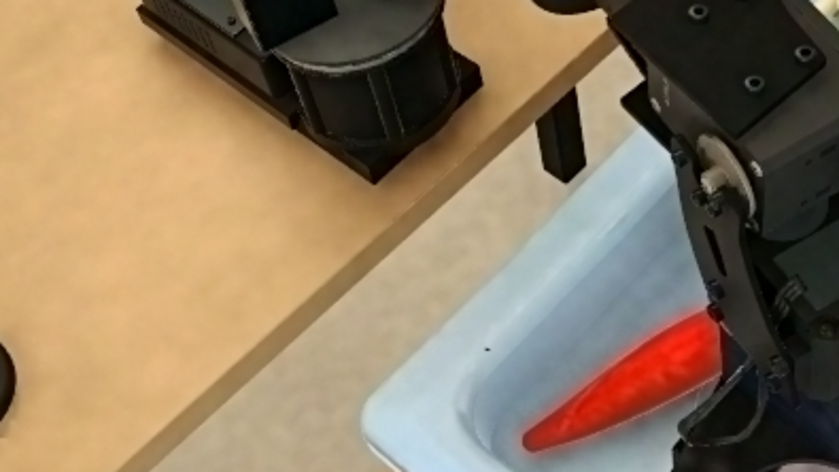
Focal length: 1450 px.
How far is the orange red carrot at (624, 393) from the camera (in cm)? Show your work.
Actual size ≈ 2.4 cm
Endpoints: (609, 366), (637, 416)
Size in pixels = √((637 − 609)² + (416 − 366)²) = 57 px
Distance = focal length × actual size ÷ size in pixels = 1450 × 2.4 ÷ 57 = 61.1 cm
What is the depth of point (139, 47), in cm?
85.6
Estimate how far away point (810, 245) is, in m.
0.34
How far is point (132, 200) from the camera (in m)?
0.79
